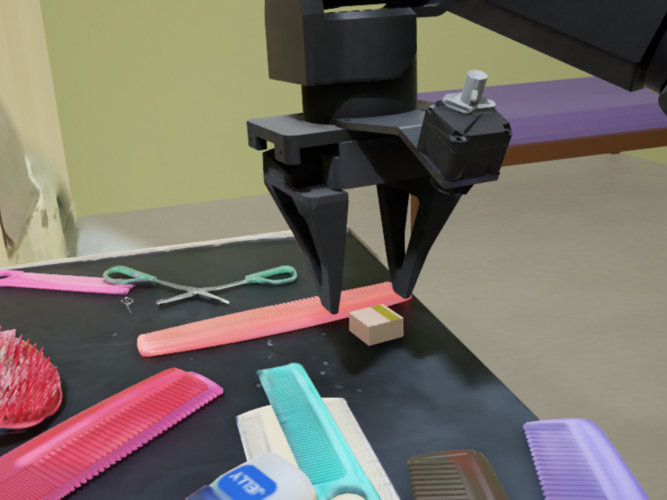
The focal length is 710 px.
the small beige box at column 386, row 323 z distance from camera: 470 mm.
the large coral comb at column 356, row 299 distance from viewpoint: 529 mm.
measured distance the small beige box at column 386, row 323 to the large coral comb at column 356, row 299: 62 mm.
